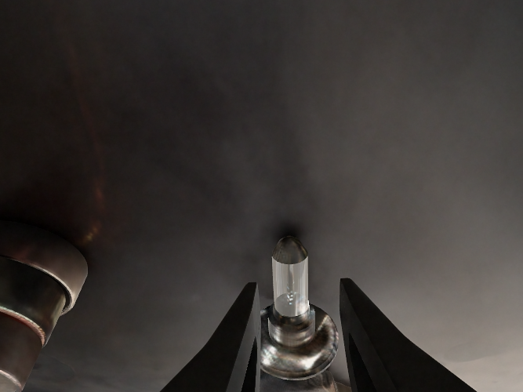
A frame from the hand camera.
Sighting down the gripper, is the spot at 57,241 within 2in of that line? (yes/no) No.
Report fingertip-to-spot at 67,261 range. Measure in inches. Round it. About 3in straight-line.
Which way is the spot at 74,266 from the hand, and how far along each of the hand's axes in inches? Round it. It needs 3in left, 0in up and 0in forward.
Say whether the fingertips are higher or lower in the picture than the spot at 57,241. In the picture, the fingertips appear lower than the spot at 57,241.
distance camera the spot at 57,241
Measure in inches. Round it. I'd estimate 4in.
